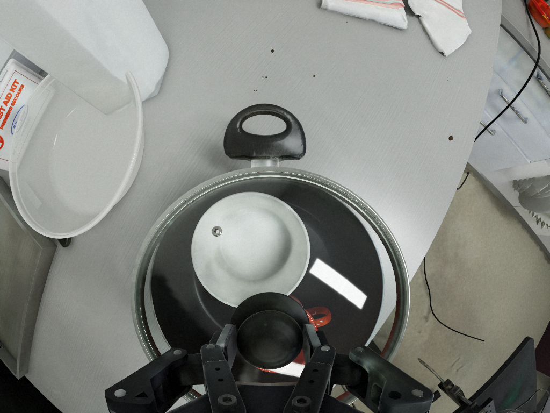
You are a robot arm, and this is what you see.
From the look of it, the white plastic bowl at pixel (x=55, y=178) is 34 centimeters from the camera.
The image puts the white towel at pixel (x=448, y=19) at a depth of 35 centimeters.
Of the black pot at pixel (x=285, y=144) and point (x=70, y=262), the shallower in depth is the black pot at pixel (x=285, y=144).
Between point (x=317, y=397) and point (x=73, y=396), the more distant from the lens is point (x=73, y=396).
In camera coordinates, point (x=499, y=256) has a depth of 132 centimeters.
